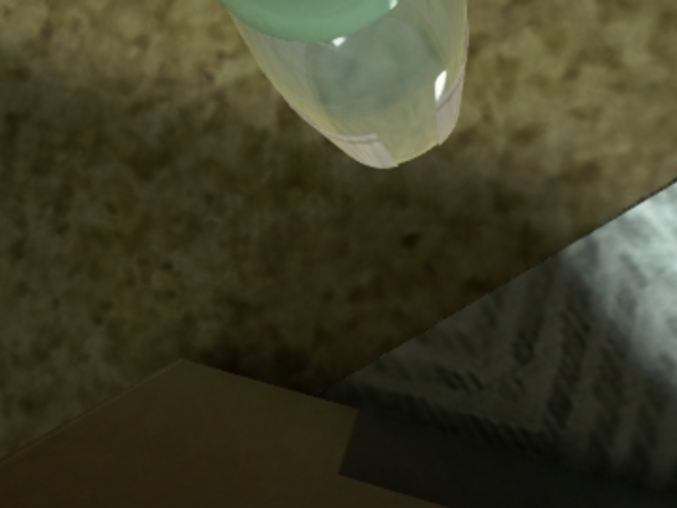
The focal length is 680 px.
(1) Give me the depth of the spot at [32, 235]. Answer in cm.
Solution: 16.5cm
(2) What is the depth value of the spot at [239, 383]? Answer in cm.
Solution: 14.1cm
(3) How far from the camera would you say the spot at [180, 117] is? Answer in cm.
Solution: 15.8cm
